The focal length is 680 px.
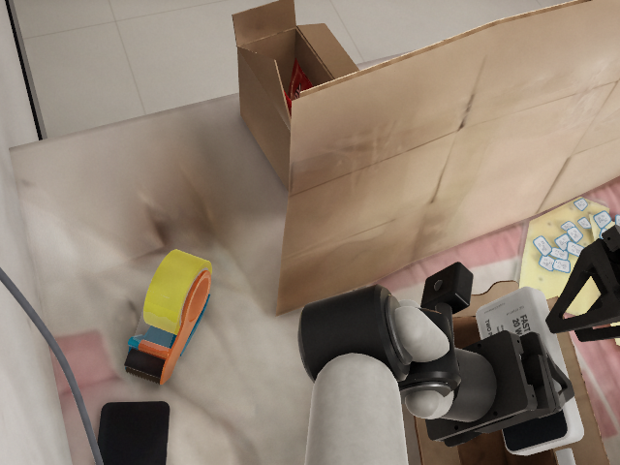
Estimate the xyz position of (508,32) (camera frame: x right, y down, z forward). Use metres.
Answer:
(0.181, -0.183, 0.620)

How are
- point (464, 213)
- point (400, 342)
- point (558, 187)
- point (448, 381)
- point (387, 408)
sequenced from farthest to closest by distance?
1. point (558, 187)
2. point (464, 213)
3. point (448, 381)
4. point (400, 342)
5. point (387, 408)

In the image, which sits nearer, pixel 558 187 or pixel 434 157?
pixel 434 157

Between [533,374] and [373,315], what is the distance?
0.199 m

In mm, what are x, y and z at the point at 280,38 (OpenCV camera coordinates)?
(-43, -281, 988)

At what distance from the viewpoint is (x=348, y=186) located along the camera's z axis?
0.706 meters

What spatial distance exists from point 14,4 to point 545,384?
1845 millimetres

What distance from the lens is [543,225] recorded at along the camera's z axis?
1.009m

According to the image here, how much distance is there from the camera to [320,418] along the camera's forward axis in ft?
1.261

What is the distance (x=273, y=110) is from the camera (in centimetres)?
92.6

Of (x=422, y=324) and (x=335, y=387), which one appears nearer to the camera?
(x=335, y=387)

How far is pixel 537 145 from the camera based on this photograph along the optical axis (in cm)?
83.2

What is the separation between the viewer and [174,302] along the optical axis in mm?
809

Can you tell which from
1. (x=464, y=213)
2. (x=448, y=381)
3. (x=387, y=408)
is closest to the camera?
(x=387, y=408)

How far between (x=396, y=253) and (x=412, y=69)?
0.361m

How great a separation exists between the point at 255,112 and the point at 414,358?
63.2 cm

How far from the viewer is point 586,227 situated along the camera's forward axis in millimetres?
1008

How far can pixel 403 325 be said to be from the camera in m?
0.427

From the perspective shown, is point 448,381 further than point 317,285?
No

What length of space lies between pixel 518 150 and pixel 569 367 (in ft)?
0.869

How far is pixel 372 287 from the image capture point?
0.440m

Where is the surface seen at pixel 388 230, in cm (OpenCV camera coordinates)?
(9.8, -0.3, 84.8)

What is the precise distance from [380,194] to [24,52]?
134.4 cm
